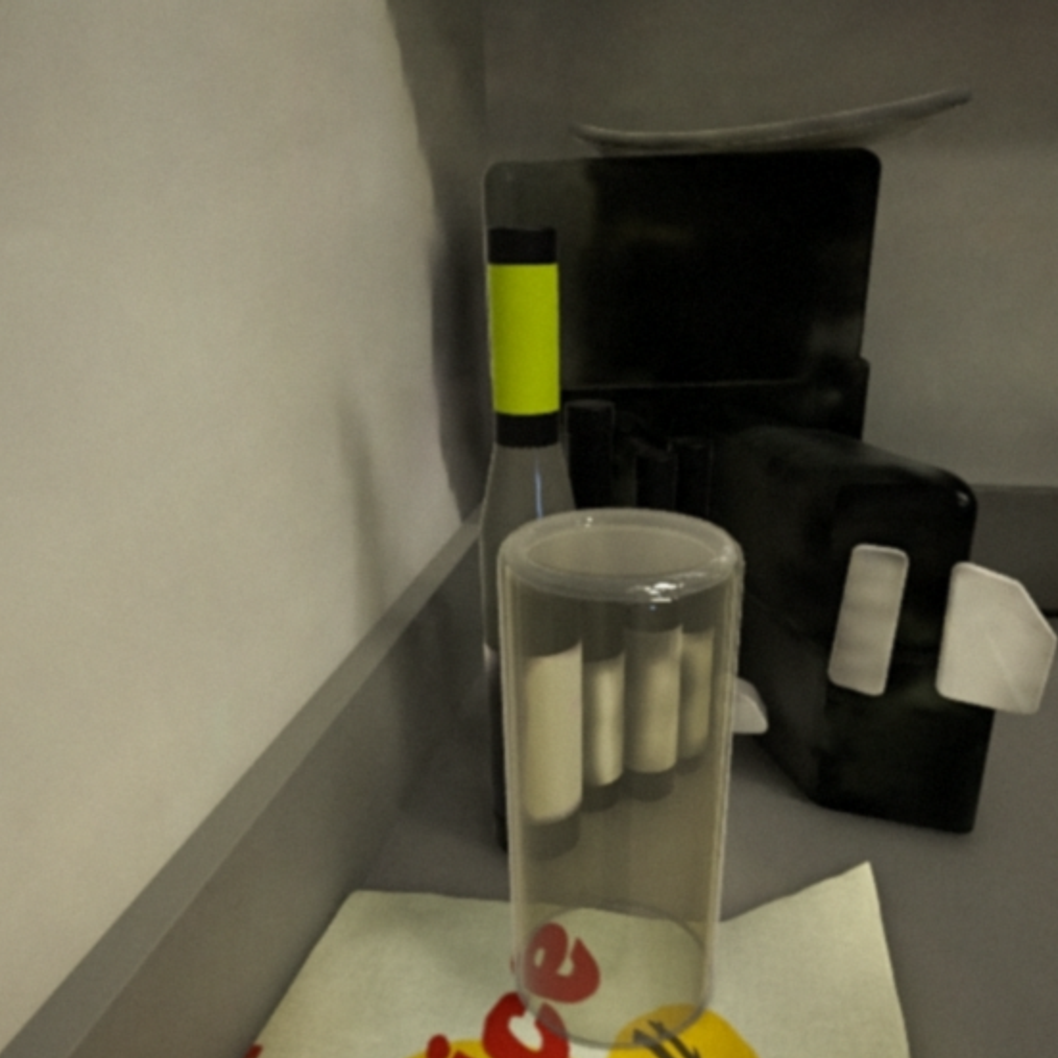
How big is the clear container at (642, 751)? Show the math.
Real span ≈ 19.8 cm
Edges: (621, 509), (621, 1050)
Apparent span = 1050 − 509 = 541 px
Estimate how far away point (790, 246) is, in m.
0.500
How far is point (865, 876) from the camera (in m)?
0.438
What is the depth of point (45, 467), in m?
0.248
